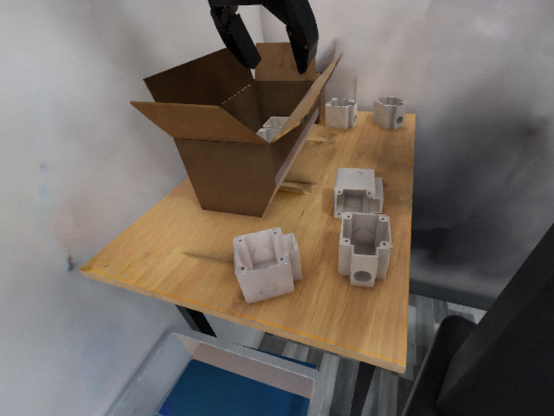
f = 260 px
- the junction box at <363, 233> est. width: 5.5 centimetres
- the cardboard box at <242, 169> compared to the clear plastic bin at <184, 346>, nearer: the cardboard box
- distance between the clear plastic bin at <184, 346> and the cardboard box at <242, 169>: 43.5 centimetres
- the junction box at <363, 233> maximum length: 8.5 centimetres
